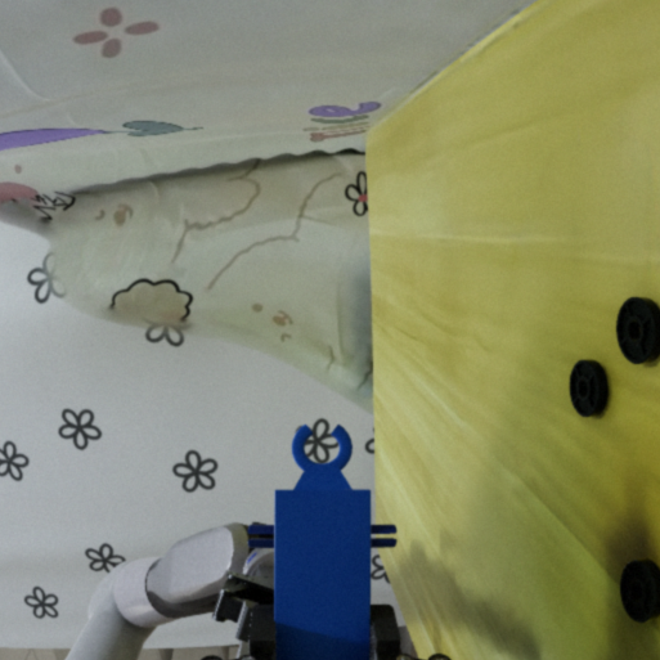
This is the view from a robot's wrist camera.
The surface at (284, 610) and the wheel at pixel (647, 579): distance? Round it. 15 cm
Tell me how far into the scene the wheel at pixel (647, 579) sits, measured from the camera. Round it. 18 cm
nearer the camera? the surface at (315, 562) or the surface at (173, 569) The surface at (315, 562)
